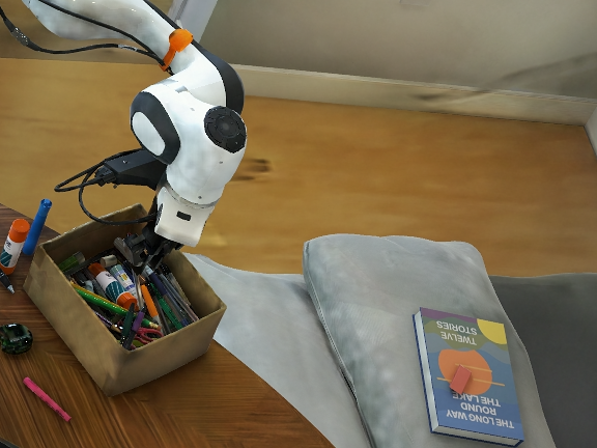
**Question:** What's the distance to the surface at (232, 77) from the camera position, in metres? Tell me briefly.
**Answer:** Around 3.26 meters.

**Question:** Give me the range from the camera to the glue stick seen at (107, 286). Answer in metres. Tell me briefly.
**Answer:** Maybe 3.45 meters.

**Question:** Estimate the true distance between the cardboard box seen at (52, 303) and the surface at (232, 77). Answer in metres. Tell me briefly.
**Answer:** Somewhere around 0.45 meters.

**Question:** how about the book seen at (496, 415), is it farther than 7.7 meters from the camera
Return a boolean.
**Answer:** false

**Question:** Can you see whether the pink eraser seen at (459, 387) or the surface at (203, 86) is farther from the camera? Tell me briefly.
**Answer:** Looks like the pink eraser seen at (459, 387).

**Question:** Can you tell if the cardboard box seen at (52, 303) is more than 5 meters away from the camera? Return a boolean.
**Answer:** false

